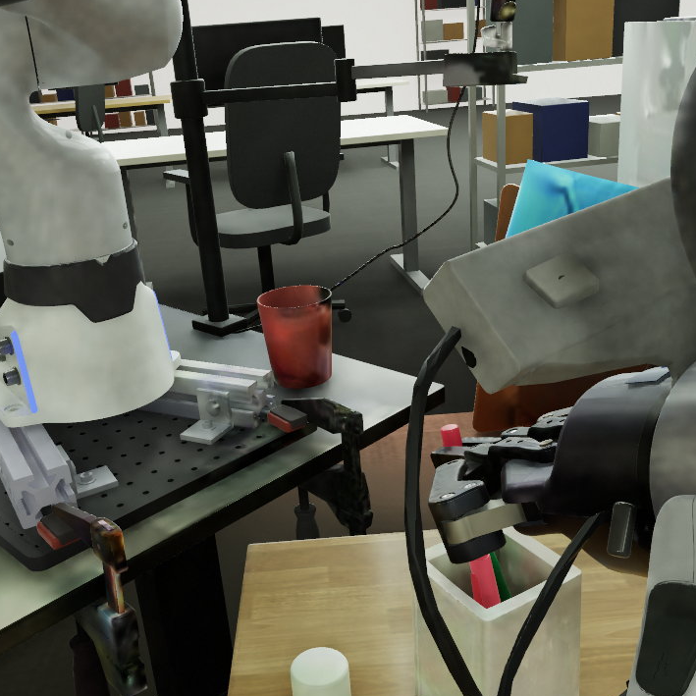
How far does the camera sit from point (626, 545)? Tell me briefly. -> Roughly 26.1 cm.
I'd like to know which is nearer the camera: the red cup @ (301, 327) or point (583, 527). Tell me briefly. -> Point (583, 527) is closer to the camera.
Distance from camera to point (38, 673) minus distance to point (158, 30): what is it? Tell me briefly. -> Roughly 95.0 cm farther from the camera.
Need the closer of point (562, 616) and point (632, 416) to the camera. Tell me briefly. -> Point (632, 416) sits closer.
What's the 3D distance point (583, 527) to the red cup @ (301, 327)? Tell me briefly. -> I'd say 63.7 cm.
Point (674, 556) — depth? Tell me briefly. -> I'd estimate 23.8 cm.
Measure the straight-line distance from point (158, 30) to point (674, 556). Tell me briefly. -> My estimate is 60.1 cm.
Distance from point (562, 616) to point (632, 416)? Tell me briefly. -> Around 20.4 cm.
